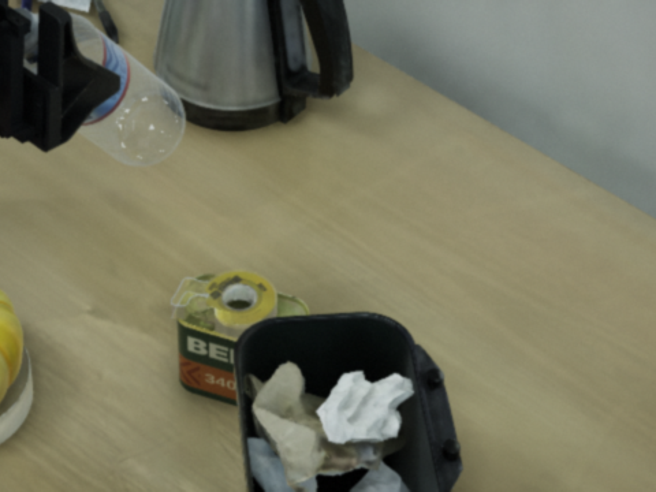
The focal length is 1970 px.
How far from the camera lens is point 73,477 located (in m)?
1.480

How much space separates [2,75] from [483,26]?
28.99 inches

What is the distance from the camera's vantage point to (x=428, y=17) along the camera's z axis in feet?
6.280

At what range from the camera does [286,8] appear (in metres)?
1.692

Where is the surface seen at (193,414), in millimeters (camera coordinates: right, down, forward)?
(-105, 131, 1528)

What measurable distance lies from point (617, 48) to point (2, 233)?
56.9cm

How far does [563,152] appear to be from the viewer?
188.7 centimetres

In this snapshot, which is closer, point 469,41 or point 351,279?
point 351,279

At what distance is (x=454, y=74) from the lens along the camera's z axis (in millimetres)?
1933

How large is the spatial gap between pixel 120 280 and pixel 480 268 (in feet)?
0.985

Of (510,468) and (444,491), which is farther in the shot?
(510,468)

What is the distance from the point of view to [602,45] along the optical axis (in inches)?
69.95

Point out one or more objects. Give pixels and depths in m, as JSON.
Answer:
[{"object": "white crumpled paper", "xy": [365, 401], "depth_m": 1.331}, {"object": "yellow tape dispenser", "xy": [224, 286], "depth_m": 1.486}]

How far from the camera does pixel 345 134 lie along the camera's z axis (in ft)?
5.795

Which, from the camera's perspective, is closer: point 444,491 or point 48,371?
point 444,491

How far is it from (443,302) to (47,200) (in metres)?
0.354

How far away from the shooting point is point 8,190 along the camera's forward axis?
1698mm

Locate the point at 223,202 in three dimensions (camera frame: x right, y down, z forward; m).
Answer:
(-0.090, -0.037, 1.697)
